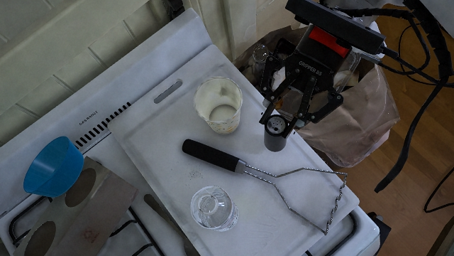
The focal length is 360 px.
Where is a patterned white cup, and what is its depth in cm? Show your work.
Position in the image: (218, 95)
Endpoints: (205, 120), (239, 86)
Span in pixels = √((239 − 205)² + (120 − 86)²) = 48 px
Physical span ≈ 8.4 cm
Depth = focal length × physical span / span in pixels = 360 × 8.4 / 48 = 63.0 cm
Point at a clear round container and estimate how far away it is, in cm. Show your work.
Position in the image: (262, 52)
Endpoints: (261, 44), (261, 63)
Span in pixels = 63 − 44 = 19 px
Physical span ≈ 5.0 cm
Depth = focal length × physical span / span in pixels = 360 × 5.0 / 19 = 94.7 cm
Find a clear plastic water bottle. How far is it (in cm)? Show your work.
Position in the image: (226, 217)
Endpoints: (197, 222), (230, 198)
Span in pixels = √((230 − 197)² + (222 − 198)²) = 41 px
Physical span ≈ 5.9 cm
Depth = focal length × physical span / span in pixels = 360 × 5.9 / 41 = 51.8 cm
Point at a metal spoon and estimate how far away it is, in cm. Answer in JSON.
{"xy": [187, 247], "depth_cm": 69.8}
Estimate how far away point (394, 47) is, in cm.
177.4
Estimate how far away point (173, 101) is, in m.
0.758
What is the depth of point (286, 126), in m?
0.576
